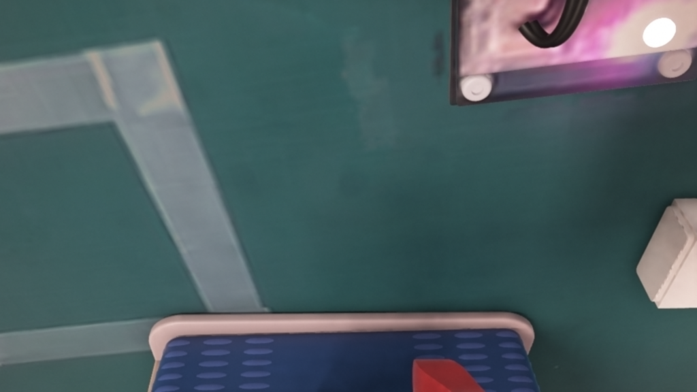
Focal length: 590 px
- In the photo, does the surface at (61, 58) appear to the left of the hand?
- Yes.
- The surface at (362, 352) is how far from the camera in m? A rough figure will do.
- 0.20 meters.
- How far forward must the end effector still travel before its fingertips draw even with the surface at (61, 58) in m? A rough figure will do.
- 0.03 meters.
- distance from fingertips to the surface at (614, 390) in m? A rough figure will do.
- 0.17 meters.
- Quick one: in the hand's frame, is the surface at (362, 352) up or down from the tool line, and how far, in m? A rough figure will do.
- Down 0.04 meters.
